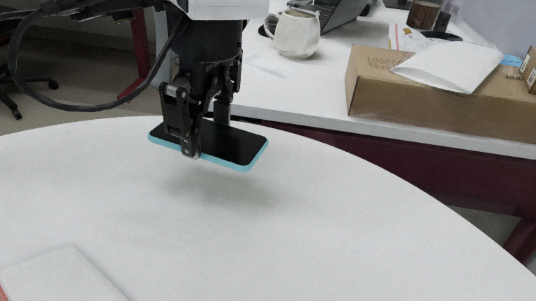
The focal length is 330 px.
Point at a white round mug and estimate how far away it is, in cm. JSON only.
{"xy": [295, 37], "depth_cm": 80.0}
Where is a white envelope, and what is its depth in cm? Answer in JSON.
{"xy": [473, 62], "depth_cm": 63.9}
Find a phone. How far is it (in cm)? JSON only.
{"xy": [224, 144], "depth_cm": 40.4}
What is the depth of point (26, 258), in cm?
33.4
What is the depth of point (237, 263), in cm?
35.0
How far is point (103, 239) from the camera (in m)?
0.360
